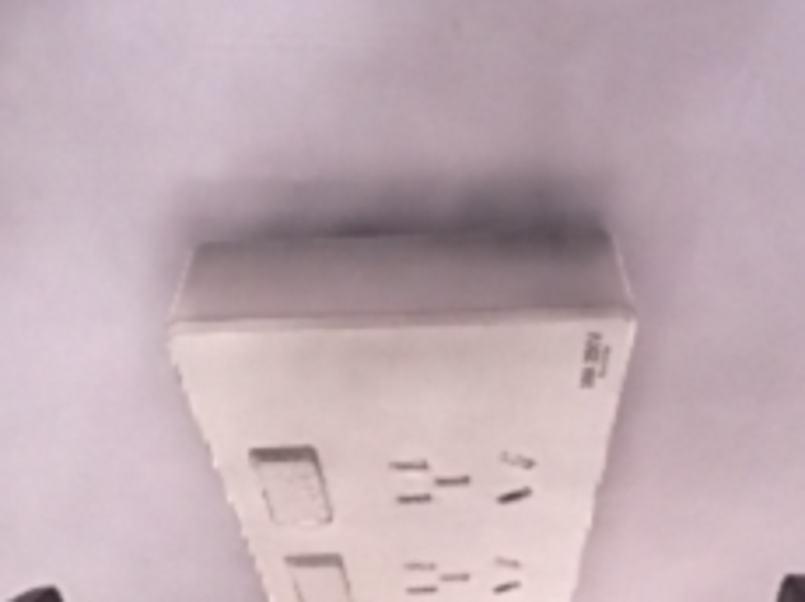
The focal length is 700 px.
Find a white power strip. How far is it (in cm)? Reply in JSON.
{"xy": [421, 572], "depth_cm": 18.6}
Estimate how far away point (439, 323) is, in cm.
12.5
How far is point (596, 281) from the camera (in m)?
0.131
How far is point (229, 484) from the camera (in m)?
0.156
